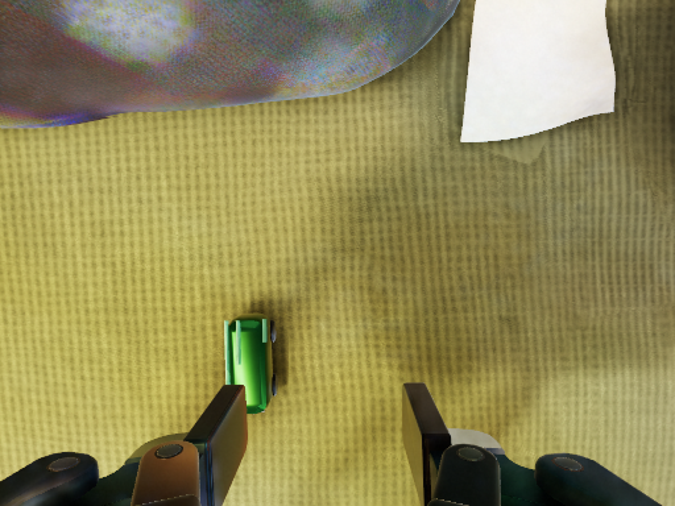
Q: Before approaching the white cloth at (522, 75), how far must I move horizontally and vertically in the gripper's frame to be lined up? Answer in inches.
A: right: 4.7 inches, up: 6.1 inches
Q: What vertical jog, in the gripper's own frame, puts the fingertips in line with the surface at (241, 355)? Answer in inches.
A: down: 0.5 inches
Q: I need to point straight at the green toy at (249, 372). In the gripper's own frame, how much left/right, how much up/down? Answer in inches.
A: left: 1.9 inches, down: 0.9 inches
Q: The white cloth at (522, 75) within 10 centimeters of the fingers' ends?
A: nope
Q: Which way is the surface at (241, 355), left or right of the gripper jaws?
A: left
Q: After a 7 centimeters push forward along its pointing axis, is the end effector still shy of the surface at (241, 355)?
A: yep
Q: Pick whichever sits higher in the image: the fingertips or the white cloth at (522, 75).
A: the white cloth at (522, 75)
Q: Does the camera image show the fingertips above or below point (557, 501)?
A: above
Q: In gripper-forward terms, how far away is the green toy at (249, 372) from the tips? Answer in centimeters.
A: 10.3 centimeters
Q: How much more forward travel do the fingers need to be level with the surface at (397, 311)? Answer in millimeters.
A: 133 millimeters
